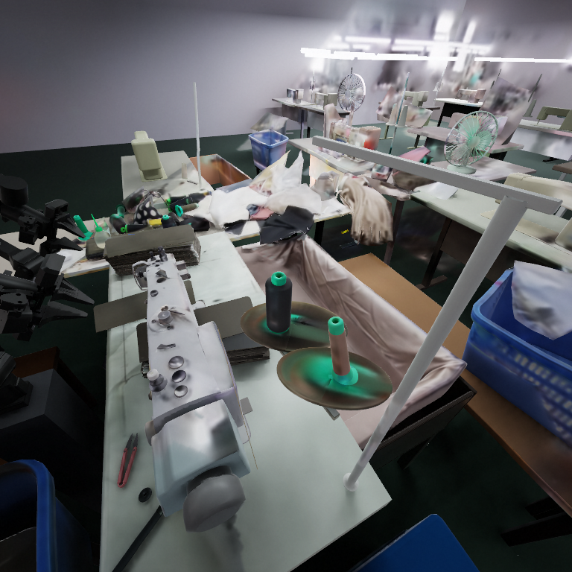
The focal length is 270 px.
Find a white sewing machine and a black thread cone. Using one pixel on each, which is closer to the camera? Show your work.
White sewing machine: pixel (187, 447), depth ≈ 40.6 cm
Black thread cone: pixel (274, 284), depth ≈ 45.3 cm
Compare the depths: 40.6 < 45.3
Closer: white sewing machine
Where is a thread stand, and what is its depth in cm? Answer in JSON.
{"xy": [512, 197], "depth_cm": 17.3}
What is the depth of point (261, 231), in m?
1.444
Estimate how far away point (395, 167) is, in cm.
22.7
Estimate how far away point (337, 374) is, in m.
0.431
